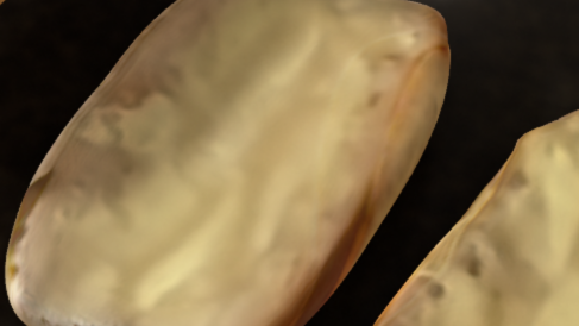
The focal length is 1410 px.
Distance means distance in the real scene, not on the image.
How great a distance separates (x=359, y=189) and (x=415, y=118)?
0.026 m

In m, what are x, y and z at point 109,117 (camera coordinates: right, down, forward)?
(-0.042, -0.011, 0.329)

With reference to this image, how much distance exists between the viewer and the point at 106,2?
38.2cm

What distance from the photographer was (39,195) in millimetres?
317

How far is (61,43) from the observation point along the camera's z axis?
37.3cm

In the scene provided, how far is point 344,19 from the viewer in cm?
35.2

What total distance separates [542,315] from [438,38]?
7.6cm

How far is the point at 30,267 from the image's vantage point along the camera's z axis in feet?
1.008

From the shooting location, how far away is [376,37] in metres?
0.348

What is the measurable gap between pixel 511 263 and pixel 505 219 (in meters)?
0.012

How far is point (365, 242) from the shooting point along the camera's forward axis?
12.64 inches

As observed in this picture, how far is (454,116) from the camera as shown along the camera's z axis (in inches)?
14.43

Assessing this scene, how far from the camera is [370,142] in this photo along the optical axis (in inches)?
12.97

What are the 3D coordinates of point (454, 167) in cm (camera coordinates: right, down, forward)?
(4.1, 0.1, 35.8)

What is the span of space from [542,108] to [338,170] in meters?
0.073

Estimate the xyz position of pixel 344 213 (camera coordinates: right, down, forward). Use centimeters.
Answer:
(1.2, 1.1, 31.6)
